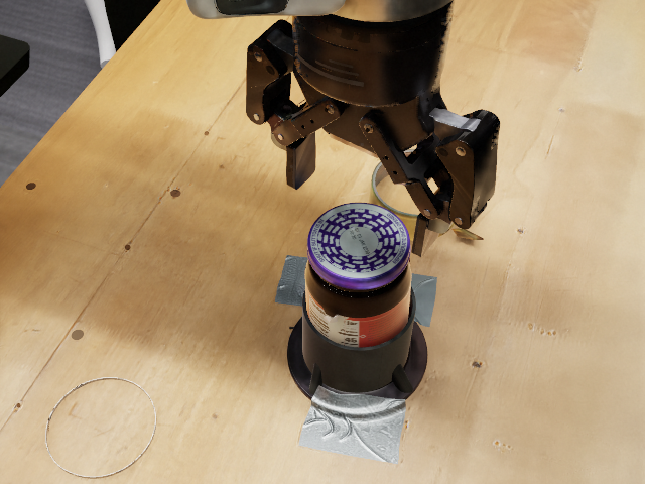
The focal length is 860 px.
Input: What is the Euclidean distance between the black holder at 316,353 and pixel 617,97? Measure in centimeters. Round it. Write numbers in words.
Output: forty-two centimetres
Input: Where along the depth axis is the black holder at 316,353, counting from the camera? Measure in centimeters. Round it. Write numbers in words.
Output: sixty centimetres
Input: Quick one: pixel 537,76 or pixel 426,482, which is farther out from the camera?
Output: pixel 537,76
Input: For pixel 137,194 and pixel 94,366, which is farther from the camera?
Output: pixel 137,194
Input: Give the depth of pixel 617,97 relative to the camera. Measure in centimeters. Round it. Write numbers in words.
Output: eighty-two centimetres
